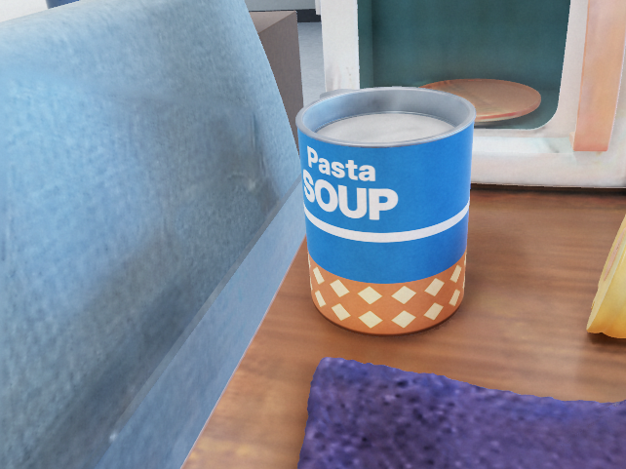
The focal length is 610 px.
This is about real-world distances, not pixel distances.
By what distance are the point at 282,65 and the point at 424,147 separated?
1.323 m

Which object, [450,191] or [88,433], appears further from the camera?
[88,433]

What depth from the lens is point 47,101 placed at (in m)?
0.263

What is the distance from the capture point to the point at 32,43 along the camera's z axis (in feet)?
0.856

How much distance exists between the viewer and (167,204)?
1.125ft

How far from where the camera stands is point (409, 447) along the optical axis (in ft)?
0.573

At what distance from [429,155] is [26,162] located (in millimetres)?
165

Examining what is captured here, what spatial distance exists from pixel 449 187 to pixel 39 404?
184mm

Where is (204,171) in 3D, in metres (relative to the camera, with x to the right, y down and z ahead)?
(-0.069, -0.040, 0.385)

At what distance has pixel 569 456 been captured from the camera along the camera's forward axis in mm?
163

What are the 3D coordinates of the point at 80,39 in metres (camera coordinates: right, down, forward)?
(-0.112, -0.094, 0.288)

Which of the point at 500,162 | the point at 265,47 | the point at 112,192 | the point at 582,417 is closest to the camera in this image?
the point at 582,417

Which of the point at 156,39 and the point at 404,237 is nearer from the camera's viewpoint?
the point at 404,237

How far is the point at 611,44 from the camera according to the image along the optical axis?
0.895 feet

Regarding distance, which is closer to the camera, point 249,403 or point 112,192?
point 249,403

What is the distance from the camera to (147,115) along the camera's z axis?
1.088 feet

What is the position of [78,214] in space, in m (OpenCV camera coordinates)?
(-0.107, -0.009, 0.274)

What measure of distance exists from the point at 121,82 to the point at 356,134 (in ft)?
0.482

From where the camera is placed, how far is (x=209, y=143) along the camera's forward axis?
393 mm

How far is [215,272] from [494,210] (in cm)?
18.1

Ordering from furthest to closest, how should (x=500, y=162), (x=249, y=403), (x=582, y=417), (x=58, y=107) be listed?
(x=500, y=162) > (x=58, y=107) > (x=249, y=403) > (x=582, y=417)

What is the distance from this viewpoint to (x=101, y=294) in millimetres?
286

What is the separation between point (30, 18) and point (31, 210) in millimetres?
96
